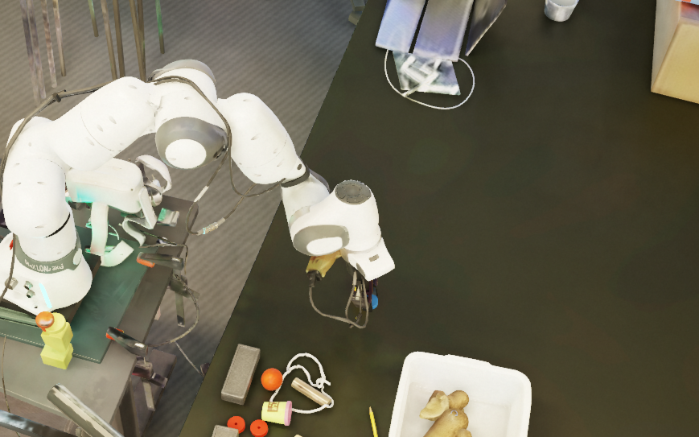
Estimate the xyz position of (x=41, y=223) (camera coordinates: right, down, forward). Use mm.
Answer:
(-545, 9, 1979)

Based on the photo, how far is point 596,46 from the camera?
3.118 m

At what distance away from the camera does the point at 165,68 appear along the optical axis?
1.986 meters

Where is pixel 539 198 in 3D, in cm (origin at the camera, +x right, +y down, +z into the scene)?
(46.6, -4.9, 276.5)

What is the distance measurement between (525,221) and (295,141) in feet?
4.158

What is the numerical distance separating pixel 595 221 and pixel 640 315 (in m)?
0.275

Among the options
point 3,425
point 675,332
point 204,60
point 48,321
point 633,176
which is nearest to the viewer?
point 3,425

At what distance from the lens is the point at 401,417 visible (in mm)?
2320

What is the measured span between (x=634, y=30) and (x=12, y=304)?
1.872 meters

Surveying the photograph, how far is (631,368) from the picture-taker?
2.484 metres

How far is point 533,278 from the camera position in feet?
8.578

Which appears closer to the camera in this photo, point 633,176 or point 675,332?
point 675,332

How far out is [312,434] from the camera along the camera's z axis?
2.324m

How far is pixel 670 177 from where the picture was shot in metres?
2.840

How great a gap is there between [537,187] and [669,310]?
0.442 m

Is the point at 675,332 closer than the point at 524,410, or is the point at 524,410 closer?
the point at 524,410

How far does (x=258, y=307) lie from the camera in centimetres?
250.7
